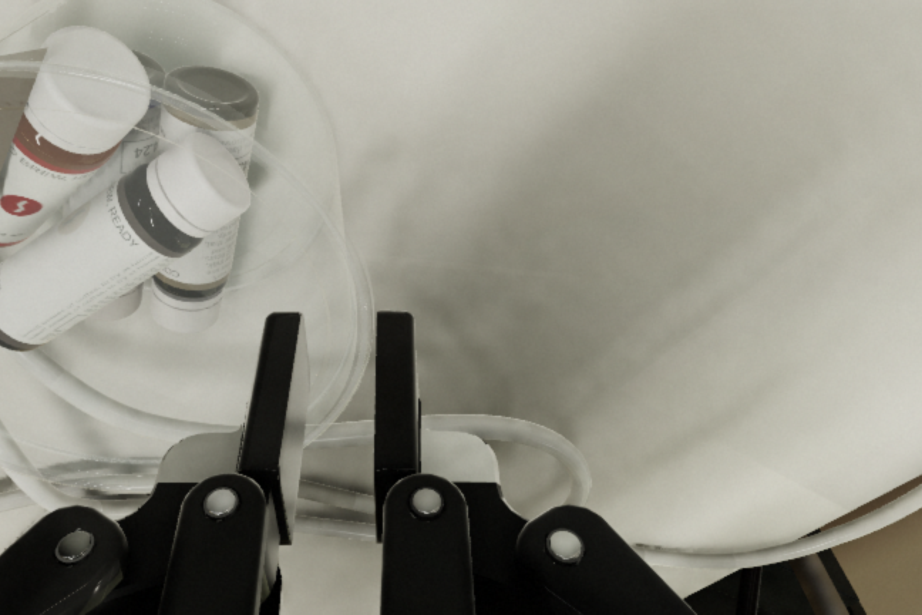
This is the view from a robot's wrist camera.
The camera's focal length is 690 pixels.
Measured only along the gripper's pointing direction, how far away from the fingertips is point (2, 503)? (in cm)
6.2 cm
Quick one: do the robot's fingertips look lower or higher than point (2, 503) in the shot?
higher
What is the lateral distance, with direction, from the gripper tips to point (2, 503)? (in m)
0.149 m to the left
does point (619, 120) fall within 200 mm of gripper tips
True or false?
true
